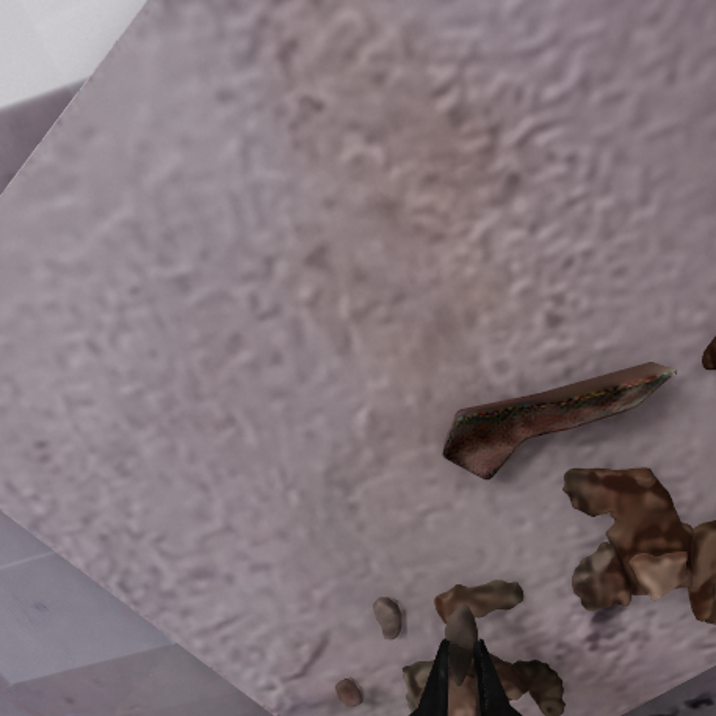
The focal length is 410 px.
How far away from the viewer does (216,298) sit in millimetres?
135

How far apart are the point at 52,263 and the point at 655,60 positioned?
16.6 centimetres

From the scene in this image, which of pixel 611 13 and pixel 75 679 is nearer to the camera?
pixel 611 13

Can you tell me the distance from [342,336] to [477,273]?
4.3cm

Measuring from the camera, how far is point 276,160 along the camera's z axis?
12.6 cm

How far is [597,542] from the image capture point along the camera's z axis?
0.116 meters

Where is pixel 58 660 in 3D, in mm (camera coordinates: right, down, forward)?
(-122, 130, 183)

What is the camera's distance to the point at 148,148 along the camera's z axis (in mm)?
133

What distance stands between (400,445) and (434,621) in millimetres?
72

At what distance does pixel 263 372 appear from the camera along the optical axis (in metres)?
0.135

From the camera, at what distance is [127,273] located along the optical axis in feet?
0.459

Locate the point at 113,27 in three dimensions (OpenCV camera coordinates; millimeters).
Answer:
(-55, -77, 139)

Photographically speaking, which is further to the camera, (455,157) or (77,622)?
(77,622)

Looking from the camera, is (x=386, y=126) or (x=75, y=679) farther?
(x=75, y=679)

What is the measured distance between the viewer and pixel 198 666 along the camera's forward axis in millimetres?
170

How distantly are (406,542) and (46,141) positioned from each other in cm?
14.7

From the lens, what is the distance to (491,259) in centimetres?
11.5
